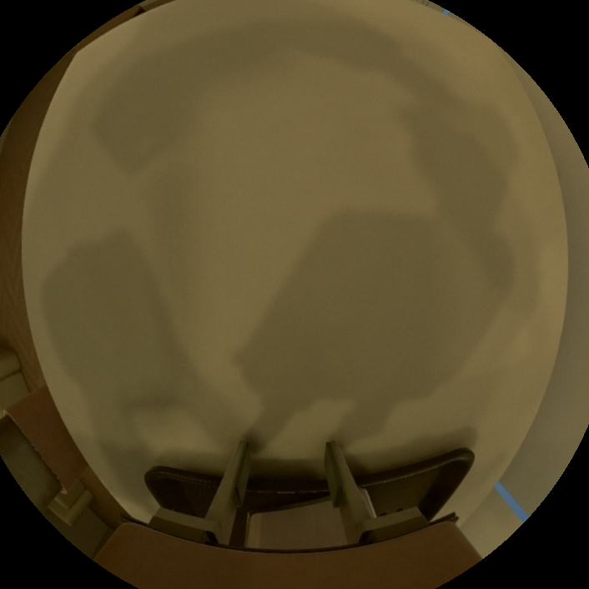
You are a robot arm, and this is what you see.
**How far from the camera would you say the spot at (470, 437) is?**
5.5 inches

**Tell me which of the spot at (524, 351) and the spot at (190, 206) sits nearer to the lens.**
the spot at (190, 206)

**How far back from the lens is the spot at (357, 160)?**
4.2 inches

**the camera and the spot at (389, 147) less than 1.8 inches apart?**
no

**For this image, determine the depth of the spot at (244, 65).**
3.7 inches

**From the spot at (111, 336), how far is the spot at (470, 437)?**
12.5 inches

**Depth to the spot at (111, 336), please.**
4.6 inches

